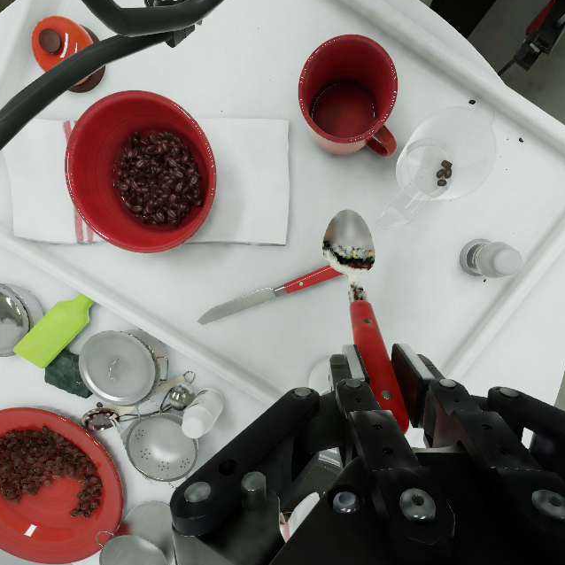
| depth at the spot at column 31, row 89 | 9.3 centimeters |
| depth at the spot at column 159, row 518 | 47.6 centimeters |
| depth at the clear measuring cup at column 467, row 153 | 36.3 centimeters |
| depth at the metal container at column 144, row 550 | 51.3 centimeters |
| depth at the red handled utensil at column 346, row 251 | 26.7 centimeters |
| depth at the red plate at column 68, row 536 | 52.1 centimeters |
